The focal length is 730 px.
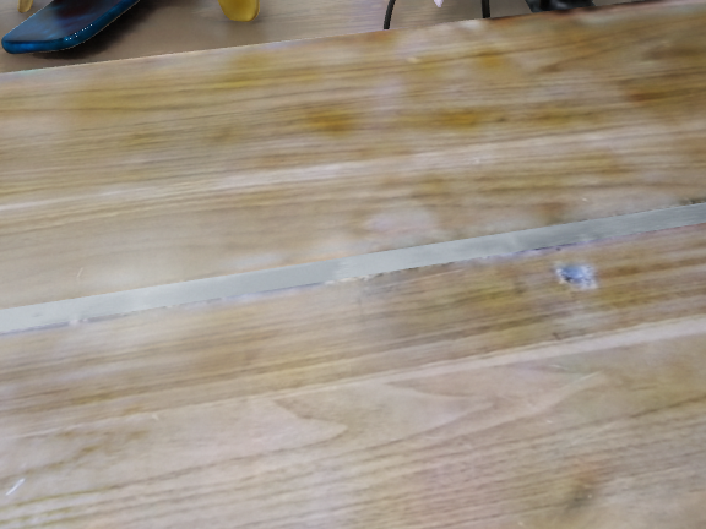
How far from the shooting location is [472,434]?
342 mm

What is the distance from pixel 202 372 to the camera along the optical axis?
37.7 centimetres

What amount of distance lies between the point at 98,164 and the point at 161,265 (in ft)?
0.38

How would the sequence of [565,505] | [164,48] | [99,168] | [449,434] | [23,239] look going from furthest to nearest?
[164,48], [99,168], [23,239], [449,434], [565,505]

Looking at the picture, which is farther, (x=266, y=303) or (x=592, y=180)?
(x=592, y=180)

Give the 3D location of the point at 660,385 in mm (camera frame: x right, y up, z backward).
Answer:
(151, -59, -352)

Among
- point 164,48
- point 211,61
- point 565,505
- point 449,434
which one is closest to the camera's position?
point 565,505

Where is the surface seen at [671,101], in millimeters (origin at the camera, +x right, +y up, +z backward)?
(228, 117, -513)

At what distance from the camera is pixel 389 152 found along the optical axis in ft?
1.62

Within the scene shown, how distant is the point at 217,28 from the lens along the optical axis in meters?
0.70

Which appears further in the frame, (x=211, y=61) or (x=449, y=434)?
(x=211, y=61)

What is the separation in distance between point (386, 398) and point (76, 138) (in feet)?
1.02

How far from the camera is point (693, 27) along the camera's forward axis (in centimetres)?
58.0

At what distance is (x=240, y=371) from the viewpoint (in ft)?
1.23

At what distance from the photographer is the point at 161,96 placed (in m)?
0.56

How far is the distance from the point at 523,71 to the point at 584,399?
293 millimetres

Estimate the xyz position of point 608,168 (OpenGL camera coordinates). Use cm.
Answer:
(16.6, 6.2, -46.7)

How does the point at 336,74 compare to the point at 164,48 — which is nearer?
the point at 336,74

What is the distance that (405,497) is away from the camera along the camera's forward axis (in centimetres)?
32.2

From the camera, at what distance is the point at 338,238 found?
0.44 meters

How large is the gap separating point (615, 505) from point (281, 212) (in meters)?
0.26

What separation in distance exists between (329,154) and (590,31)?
255 mm

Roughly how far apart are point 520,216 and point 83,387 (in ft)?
0.86
